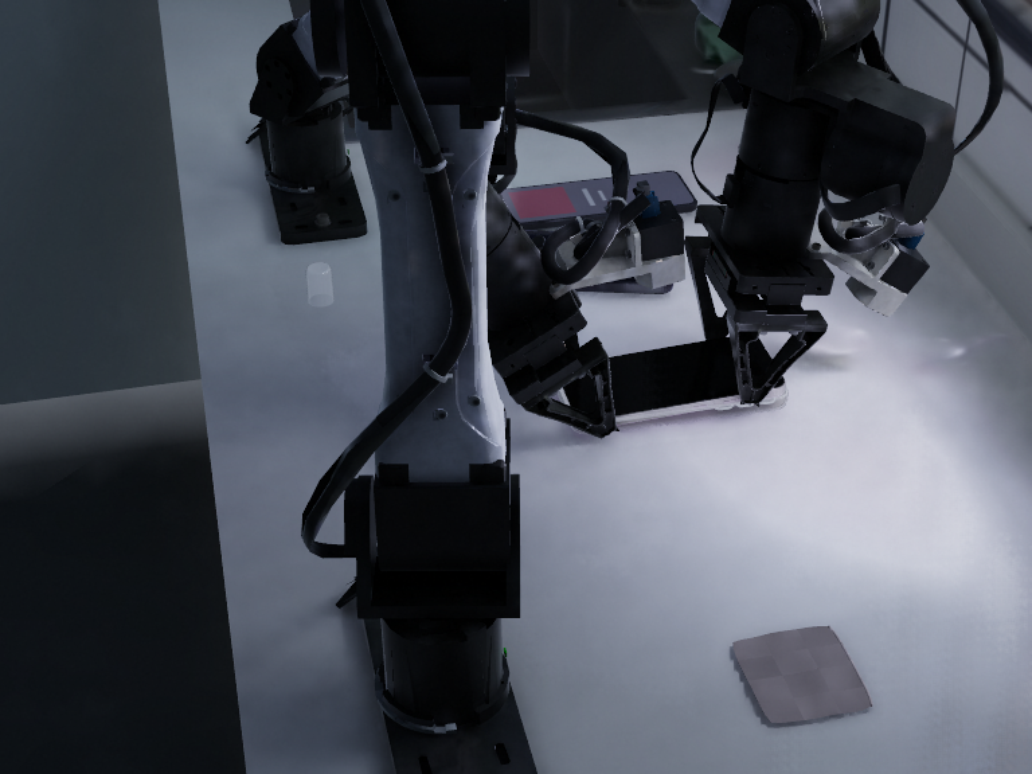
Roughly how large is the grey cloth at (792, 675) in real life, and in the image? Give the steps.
Actual size ≈ 6.1 cm
Edges: (748, 683), (855, 665)
Size in pixels = √((855 - 748)² + (683 - 665)²) = 109 px
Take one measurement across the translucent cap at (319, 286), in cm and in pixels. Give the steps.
Actual size ≈ 3.3 cm
Edges: (317, 262), (322, 306)
Size in pixels = √((322 - 317)² + (306 - 262)²) = 44 px
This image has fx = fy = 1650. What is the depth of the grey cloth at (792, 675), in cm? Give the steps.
Distance from the camera = focal length · actual size / size in pixels = 1650 · 6.1 / 109 = 92.3 cm
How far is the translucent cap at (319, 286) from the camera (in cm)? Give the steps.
Distance from the camera = focal length · actual size / size in pixels = 1650 · 3.3 / 44 = 123.8 cm
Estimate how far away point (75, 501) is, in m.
2.42
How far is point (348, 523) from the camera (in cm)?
82.6
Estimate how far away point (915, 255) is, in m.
1.09
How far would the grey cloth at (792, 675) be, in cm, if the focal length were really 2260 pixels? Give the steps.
Distance from the camera = focal length · actual size / size in pixels = 2260 · 6.1 / 109 = 126.5 cm
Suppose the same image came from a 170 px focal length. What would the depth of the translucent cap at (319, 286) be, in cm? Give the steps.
Distance from the camera = focal length · actual size / size in pixels = 170 · 3.3 / 44 = 12.8 cm
